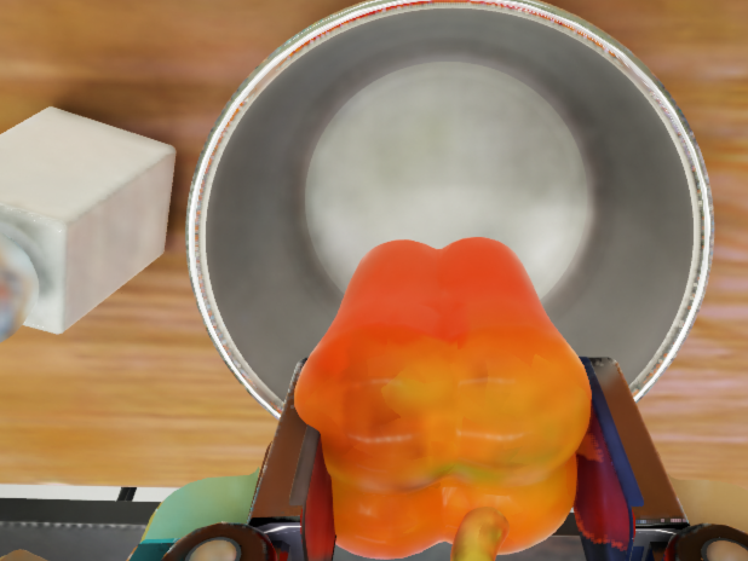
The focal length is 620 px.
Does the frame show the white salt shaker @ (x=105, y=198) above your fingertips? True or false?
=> True.
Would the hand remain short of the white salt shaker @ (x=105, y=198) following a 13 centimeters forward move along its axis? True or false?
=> false
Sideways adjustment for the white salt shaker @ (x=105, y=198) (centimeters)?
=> 8 centimeters left or so.
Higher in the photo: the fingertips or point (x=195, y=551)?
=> In the photo, the fingertips appear higher than point (x=195, y=551).
